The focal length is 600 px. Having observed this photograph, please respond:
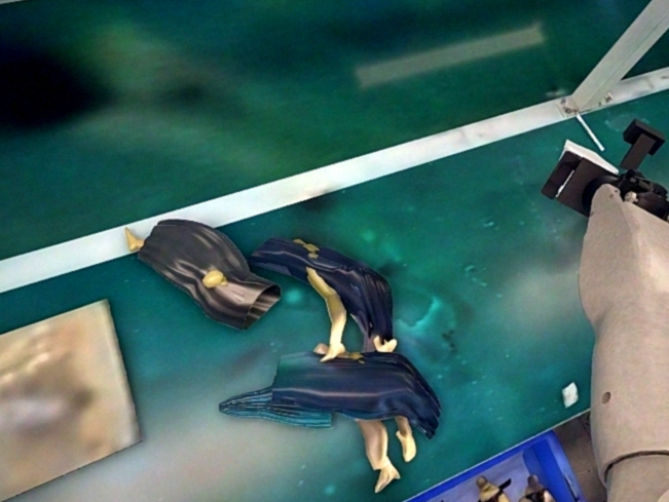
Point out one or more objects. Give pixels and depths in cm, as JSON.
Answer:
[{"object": "doll", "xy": [206, 263], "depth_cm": 69.9}, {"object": "flat square board", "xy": [26, 386], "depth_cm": 66.9}]

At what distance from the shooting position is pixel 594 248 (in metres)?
0.615

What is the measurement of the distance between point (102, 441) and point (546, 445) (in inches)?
30.87

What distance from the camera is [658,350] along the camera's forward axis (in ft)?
1.559

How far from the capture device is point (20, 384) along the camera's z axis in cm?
66.8

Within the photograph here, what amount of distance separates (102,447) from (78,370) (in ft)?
0.297

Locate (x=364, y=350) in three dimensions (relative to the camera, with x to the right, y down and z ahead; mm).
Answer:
(37, 123, 737)

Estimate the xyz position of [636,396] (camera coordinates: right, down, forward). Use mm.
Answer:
(232, 112, 455)

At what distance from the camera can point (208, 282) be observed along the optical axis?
0.693 metres

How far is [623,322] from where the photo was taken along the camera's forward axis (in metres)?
0.515

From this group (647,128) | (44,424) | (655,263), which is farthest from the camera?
(647,128)

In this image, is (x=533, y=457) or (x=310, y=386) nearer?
(x=310, y=386)

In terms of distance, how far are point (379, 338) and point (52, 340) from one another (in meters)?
0.379

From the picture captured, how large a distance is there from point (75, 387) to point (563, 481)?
841 millimetres

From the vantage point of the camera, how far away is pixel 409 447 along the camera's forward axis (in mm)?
710

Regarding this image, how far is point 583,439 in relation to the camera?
1288 millimetres

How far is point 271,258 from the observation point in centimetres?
73.9

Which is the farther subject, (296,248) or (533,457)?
(533,457)
